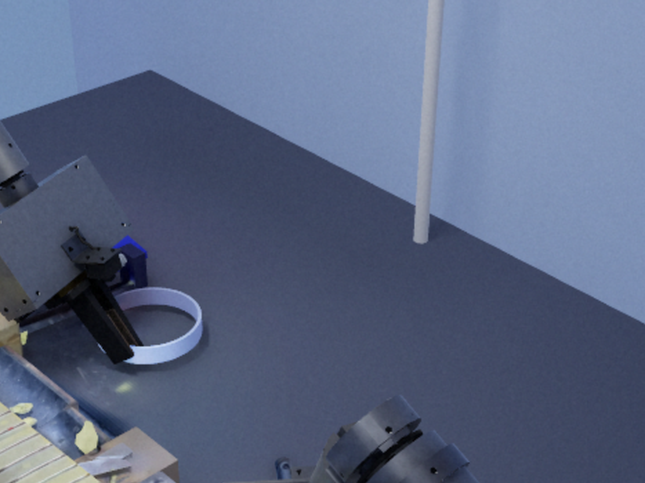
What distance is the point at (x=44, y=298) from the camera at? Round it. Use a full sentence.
From the viewpoint of this photo, the point at (x=44, y=298) is 107 centimetres away.
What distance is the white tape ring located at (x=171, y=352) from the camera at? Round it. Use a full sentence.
From the viewpoint of this photo, the white tape ring located at (x=171, y=352) is 115 centimetres away.
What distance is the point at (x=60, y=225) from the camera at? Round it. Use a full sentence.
From the viewpoint of this photo, the point at (x=60, y=225) is 111 centimetres away.
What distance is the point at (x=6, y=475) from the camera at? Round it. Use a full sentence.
From the viewpoint of this photo, the point at (x=6, y=475) is 89 centimetres away.
